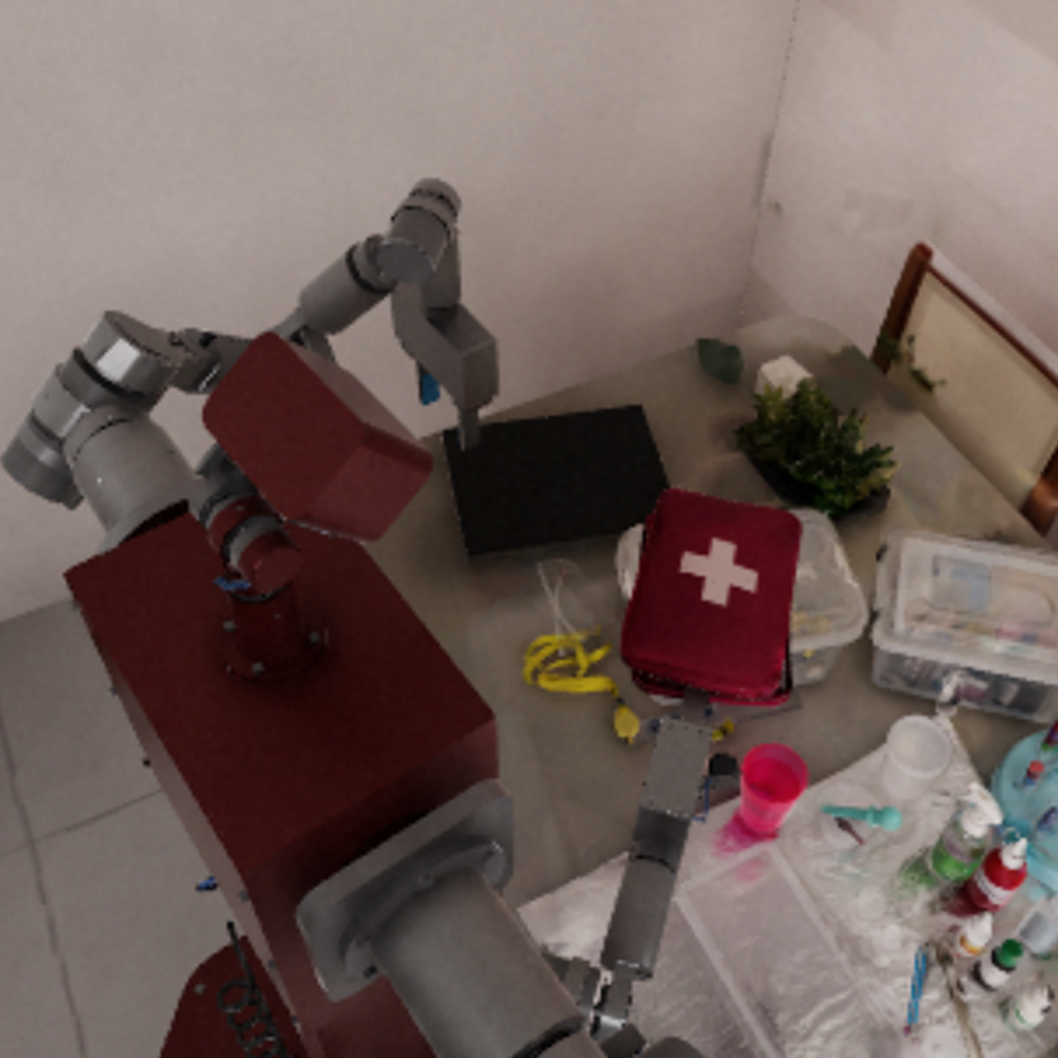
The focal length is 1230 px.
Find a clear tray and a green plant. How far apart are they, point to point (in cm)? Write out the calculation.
Clear tray: pixel (783, 979), depth ≈ 115.7 cm
Green plant: pixel (794, 466), depth ≈ 151.2 cm
Offset in the image plane ≈ 49.0 cm
Depth offset = 151.2 − 115.7 = 35.5 cm
Straight-line distance = √(offset in the image plane² + depth offset²) = √(49.0² + 35.5²) = 60.5 cm
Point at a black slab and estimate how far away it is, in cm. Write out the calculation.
Position in the image: (504, 487)
Edge pixels: (454, 497), (663, 465)
Span in pixels = √((663 − 454)² + (497 − 465)²) = 211 px
True span ≈ 26.7 cm
Distance = focal length × true span ÷ span in pixels = 1230 × 26.7 ÷ 211 = 155.6 cm
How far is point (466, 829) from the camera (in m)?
0.752
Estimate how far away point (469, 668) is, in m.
1.367
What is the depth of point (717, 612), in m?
1.117
